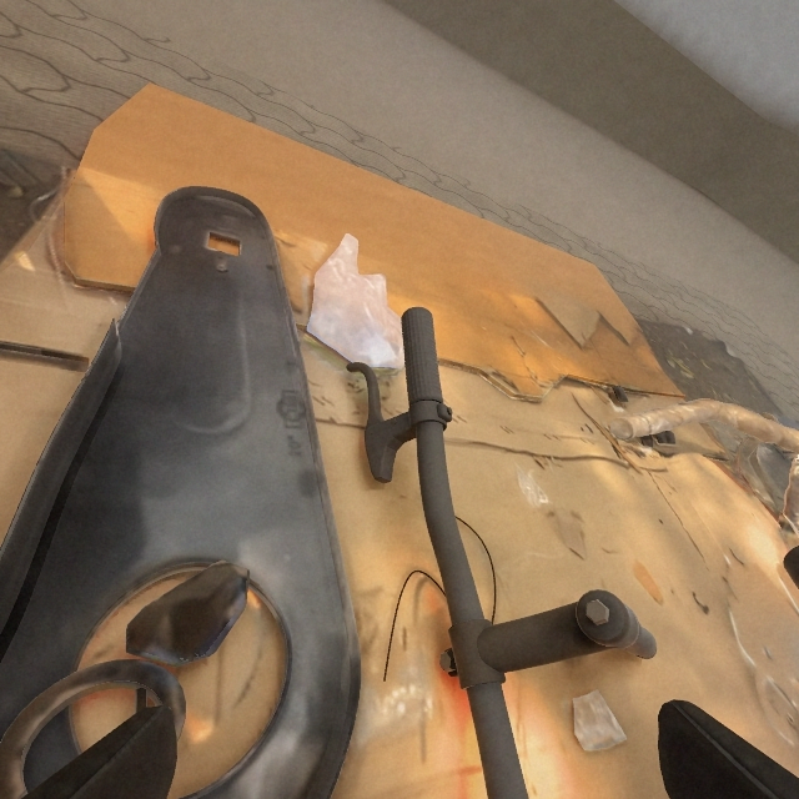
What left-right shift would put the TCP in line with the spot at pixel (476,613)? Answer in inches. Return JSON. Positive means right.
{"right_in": 2.1}

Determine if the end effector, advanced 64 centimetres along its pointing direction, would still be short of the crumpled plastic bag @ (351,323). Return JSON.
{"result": false}

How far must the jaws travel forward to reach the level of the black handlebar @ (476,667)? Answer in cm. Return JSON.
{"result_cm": 17.7}

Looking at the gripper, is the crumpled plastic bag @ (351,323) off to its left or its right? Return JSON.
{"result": "left"}

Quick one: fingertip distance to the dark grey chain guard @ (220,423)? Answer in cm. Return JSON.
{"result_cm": 32.0}

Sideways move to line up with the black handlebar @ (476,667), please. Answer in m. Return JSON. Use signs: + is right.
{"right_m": 0.048}

